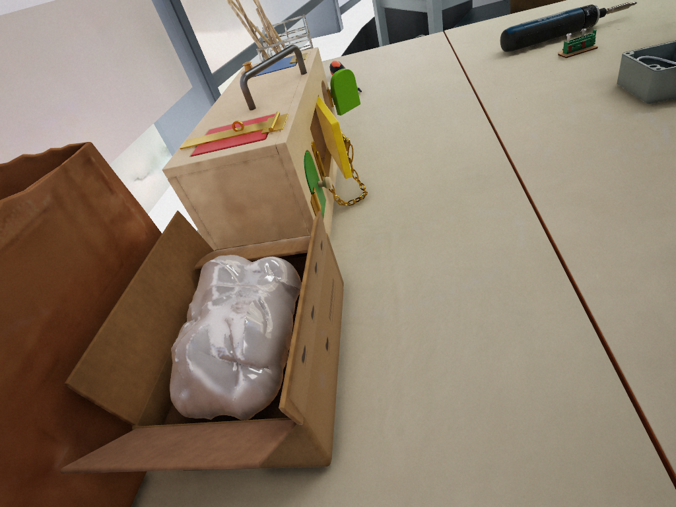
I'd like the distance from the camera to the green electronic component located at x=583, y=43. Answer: about 61.9 centimetres
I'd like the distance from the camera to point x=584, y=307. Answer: about 28.7 centimetres
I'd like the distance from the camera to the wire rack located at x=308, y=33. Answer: about 56.7 centimetres
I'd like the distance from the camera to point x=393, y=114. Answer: about 62.8 centimetres
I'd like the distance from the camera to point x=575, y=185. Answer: about 38.6 centimetres
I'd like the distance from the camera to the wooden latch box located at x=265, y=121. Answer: about 35.1 centimetres
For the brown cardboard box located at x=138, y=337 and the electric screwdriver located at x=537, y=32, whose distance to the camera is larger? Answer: the electric screwdriver
